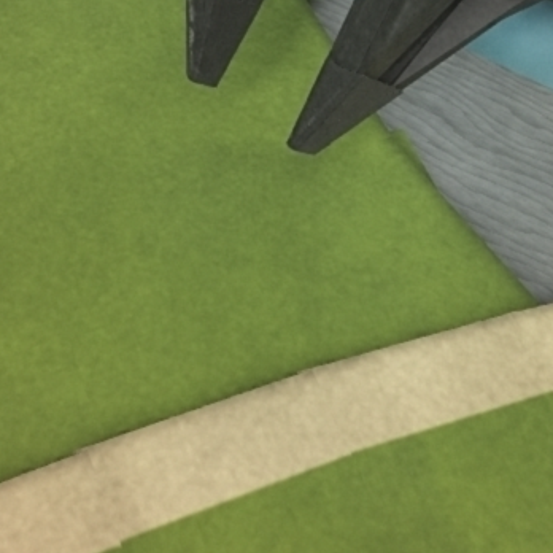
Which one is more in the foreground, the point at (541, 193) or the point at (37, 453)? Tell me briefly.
The point at (37, 453), I think.

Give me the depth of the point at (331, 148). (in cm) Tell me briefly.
The depth is 32.6 cm.

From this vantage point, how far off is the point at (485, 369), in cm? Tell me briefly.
Looks like 27.2 cm.

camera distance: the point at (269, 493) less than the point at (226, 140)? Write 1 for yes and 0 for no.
1

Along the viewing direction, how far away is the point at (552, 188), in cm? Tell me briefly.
32.7 cm, roughly.

